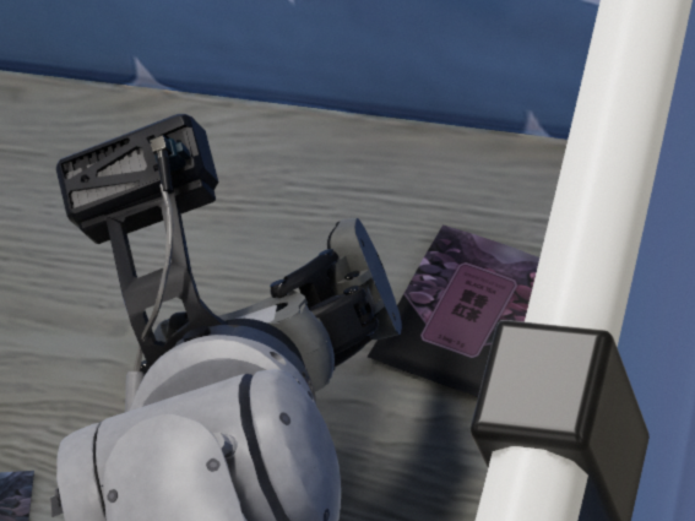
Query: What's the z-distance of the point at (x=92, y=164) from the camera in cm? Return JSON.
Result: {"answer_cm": 116.6}
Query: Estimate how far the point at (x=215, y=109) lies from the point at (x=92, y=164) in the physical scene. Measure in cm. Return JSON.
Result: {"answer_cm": 33.2}
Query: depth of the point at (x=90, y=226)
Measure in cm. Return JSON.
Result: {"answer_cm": 116.5}
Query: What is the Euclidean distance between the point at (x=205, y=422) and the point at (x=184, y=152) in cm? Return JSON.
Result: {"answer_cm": 16.9}
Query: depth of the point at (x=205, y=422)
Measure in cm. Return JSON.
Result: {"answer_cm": 102.1}
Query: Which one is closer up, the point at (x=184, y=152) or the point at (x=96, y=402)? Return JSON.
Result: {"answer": "point at (x=184, y=152)"}
